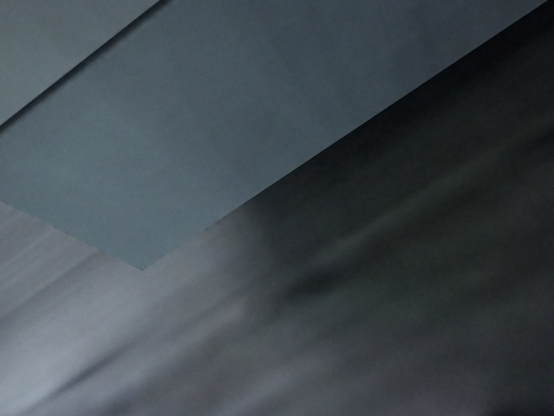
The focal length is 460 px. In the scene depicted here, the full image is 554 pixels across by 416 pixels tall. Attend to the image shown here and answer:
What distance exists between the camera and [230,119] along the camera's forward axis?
0.239 metres

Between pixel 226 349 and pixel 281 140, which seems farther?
pixel 226 349

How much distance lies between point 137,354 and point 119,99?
287 mm

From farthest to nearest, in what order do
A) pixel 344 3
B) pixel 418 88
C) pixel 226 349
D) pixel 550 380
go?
1. pixel 418 88
2. pixel 226 349
3. pixel 550 380
4. pixel 344 3

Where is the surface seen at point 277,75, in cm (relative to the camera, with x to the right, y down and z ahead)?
(0.0, -6.6, 23.1)

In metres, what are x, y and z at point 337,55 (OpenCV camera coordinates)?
(0.030, -0.078, 0.237)

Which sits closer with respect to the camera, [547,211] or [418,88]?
[547,211]

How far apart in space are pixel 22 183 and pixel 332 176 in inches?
10.48

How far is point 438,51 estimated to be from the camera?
268 mm

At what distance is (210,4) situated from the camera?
7.37 inches

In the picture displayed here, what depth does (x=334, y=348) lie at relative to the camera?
0.352 m

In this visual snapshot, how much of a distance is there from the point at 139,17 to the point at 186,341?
0.295 metres

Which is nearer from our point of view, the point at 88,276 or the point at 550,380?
the point at 550,380

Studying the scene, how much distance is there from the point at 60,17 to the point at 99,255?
1.194 ft

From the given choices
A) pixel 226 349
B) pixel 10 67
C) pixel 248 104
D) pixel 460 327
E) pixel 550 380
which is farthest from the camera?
pixel 226 349

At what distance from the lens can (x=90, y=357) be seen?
436 millimetres

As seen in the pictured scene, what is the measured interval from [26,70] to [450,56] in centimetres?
22.5

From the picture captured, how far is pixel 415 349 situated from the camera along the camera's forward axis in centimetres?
33.1

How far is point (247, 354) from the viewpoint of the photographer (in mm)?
376

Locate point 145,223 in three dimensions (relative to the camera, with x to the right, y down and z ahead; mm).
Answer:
(-79, 9, 272)

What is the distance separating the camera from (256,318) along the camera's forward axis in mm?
387

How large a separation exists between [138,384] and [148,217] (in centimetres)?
20.7

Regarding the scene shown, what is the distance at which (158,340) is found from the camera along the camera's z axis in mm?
414
